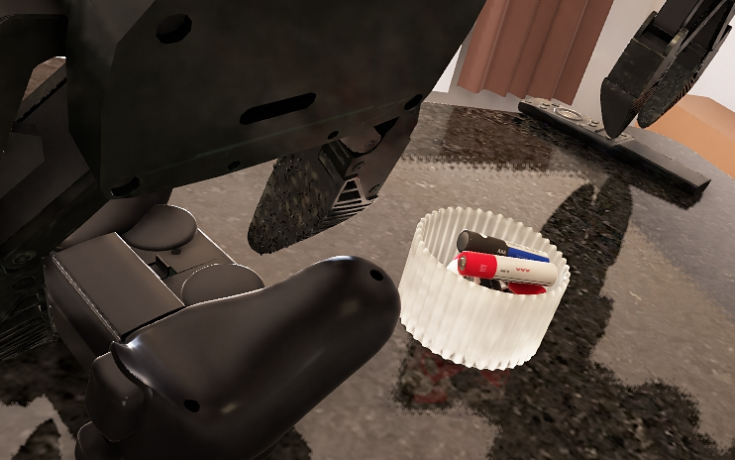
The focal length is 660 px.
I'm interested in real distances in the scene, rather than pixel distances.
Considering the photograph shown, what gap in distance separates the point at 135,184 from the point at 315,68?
3.8 centimetres

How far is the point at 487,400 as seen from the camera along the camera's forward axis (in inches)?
10.28

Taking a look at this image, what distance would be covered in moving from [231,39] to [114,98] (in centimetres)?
1.9

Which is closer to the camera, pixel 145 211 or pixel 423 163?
pixel 145 211

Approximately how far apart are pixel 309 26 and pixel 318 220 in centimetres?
11.8

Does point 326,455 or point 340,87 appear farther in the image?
point 326,455

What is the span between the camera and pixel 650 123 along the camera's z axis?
545 mm

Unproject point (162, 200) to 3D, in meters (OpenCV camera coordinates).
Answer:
(-0.081, -0.012, 0.262)

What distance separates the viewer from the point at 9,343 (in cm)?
16.8

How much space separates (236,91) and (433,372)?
0.18m

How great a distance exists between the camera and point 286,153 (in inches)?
5.46

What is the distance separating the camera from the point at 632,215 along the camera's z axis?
1.458 feet

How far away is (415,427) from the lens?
0.24m

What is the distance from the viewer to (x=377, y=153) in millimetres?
203

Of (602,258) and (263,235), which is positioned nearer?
(263,235)

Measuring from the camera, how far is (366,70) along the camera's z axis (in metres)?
0.13

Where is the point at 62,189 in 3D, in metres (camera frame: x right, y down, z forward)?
(-0.062, -0.008, 0.135)
